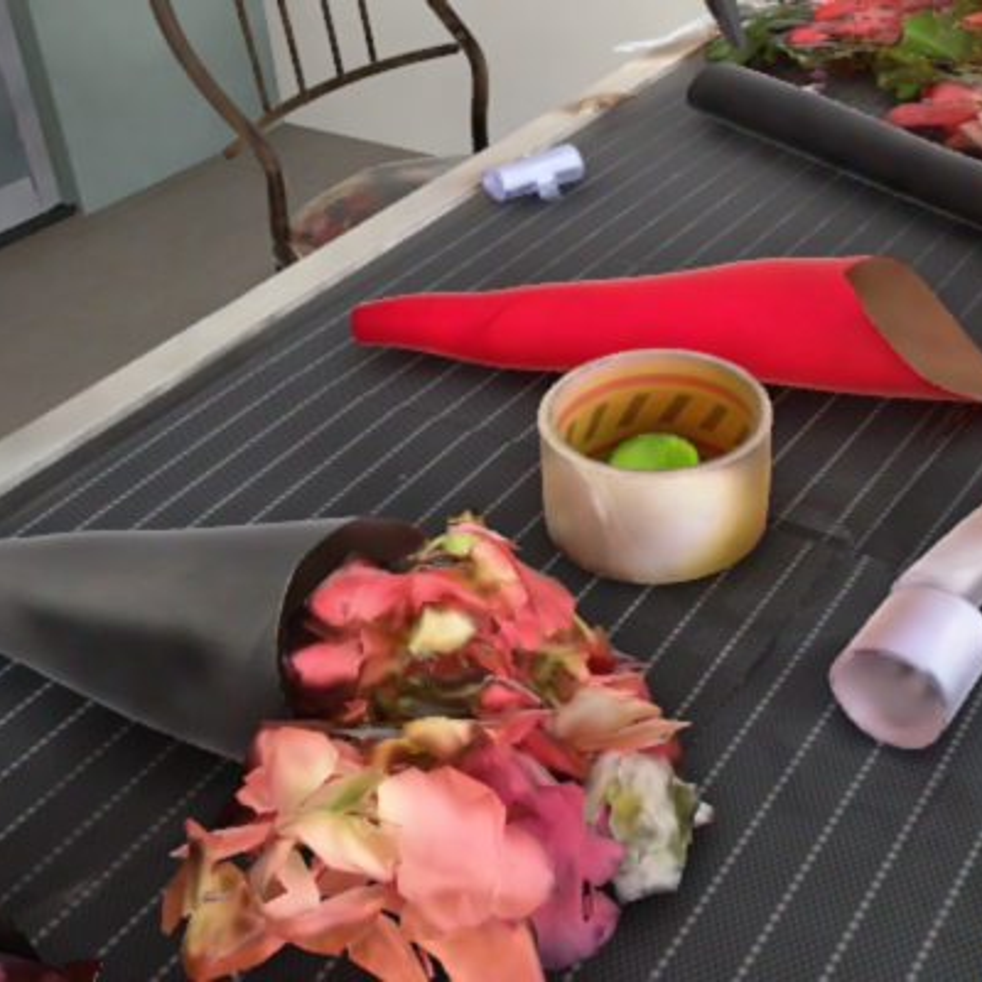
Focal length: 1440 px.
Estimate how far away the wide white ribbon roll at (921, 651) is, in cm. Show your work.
Real size ≈ 5.1 cm
Opposite edges: (864, 729), (962, 598)
Apparent size = √((962 - 864)² + (729 - 598)²) = 164 px
Distance = focal length × real size / apparent size = 1440 × 5.1 / 164 = 44.8 cm
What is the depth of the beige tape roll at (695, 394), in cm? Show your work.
Real size ≈ 8.2 cm
Opposite edges: (543, 466), (770, 466)
Apparent size = 770 - 543 = 227 px
Distance = focal length × real size / apparent size = 1440 × 8.2 / 227 = 52.0 cm
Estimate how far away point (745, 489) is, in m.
0.511
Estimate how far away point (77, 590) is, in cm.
44.9
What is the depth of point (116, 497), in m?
0.585
